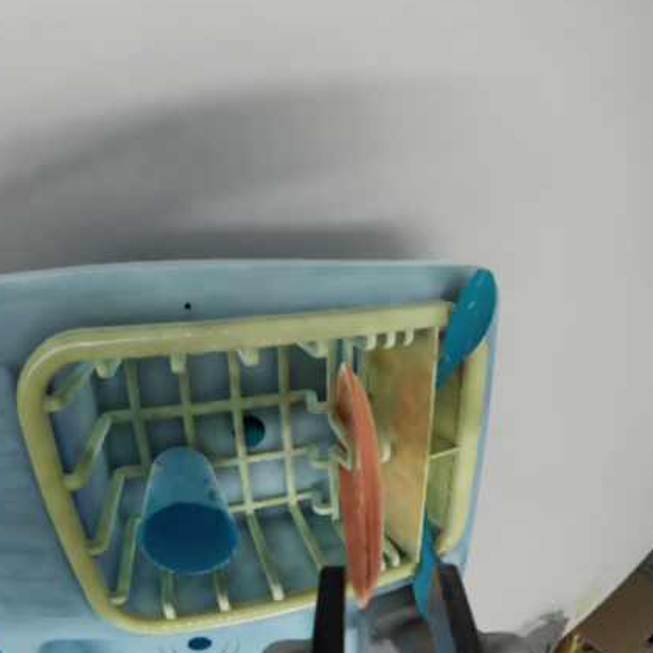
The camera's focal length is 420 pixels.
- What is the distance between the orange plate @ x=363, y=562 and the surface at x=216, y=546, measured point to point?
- The surface at x=216, y=546 lies at a distance from the orange plate @ x=363, y=562 of about 63 millimetres.
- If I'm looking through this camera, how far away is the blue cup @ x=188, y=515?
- The camera sees the blue cup @ x=188, y=515 at a depth of 187 millimetres.
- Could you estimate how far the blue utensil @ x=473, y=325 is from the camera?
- The distance between the lens and the blue utensil @ x=473, y=325 is 159 millimetres.
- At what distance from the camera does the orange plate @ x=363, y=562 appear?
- In camera coordinates, the orange plate @ x=363, y=562 has a depth of 163 millimetres.
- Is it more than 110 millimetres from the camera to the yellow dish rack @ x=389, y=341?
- Yes
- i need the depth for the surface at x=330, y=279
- The distance between the lens and the surface at x=330, y=279 is 147 millimetres.
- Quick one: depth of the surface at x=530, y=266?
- From where the picture was taken, the surface at x=530, y=266 is about 310 millimetres away.
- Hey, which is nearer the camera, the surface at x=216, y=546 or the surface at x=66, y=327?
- In the comparison between the surface at x=216, y=546 and the surface at x=66, y=327, the closer to the camera is the surface at x=66, y=327.
